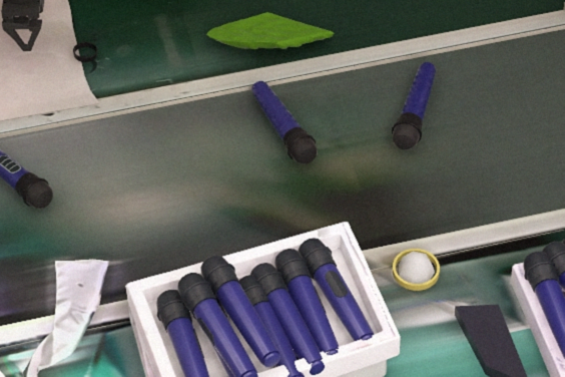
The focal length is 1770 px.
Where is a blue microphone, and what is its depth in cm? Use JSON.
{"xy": [18, 174], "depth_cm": 292.8}
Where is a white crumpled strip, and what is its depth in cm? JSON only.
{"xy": [75, 302], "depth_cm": 277.3}
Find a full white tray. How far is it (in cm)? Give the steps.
Position in the image: (337, 328)
Edge pixels: (146, 348), (378, 289)
Size in the image = √((378 - 146)² + (348 - 289)²) = 239 px
Physical size ≈ 35.9 cm
Depth = focal length · physical size / size in the image = 1770 · 35.9 / 239 = 265.9 cm
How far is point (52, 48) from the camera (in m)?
3.19
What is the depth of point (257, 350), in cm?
255.1
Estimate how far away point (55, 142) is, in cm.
303.8
